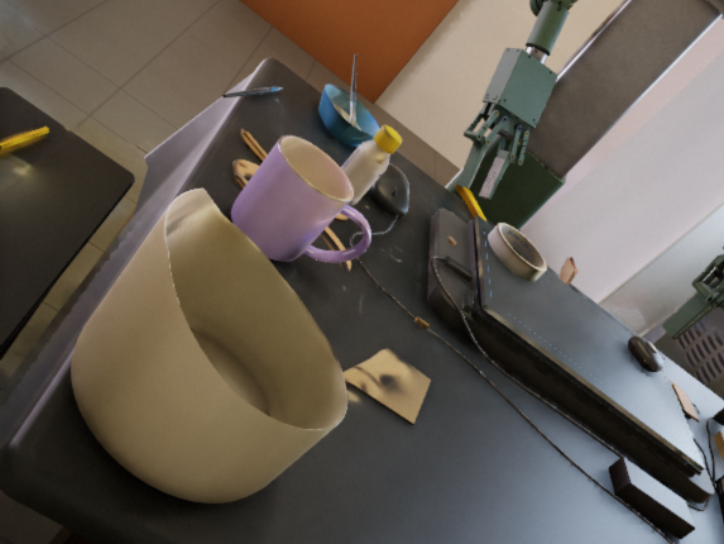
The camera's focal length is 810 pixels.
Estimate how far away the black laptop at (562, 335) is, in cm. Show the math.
Actual span ≈ 38.0 cm
Opposite edges: (468, 261), (694, 438)
Apparent span = sqrt((694 - 468)^2 + (438 - 261)^2) = 287 px
Depth = focal length * actual span / apparent span = 810 * 38.0 / 287 = 107.2 cm
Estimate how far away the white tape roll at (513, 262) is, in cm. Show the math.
Actual span ≈ 8.6 cm
Opposite edges: (493, 229), (539, 275)
Apparent span = sqrt((539 - 493)^2 + (275 - 229)^2) = 65 px
Depth = focal length * actual span / apparent span = 810 * 8.6 / 65 = 107.2 cm
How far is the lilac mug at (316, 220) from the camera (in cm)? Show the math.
Actual span ≈ 12.9 cm
Opposite edges: (254, 173), (361, 254)
Apparent span = sqrt((361 - 254)^2 + (254 - 173)^2) = 134 px
Depth = focal length * actual span / apparent span = 810 * 12.9 / 134 = 78.0 cm
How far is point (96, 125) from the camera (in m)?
2.230
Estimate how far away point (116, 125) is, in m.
2.299
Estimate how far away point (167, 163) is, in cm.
114.5
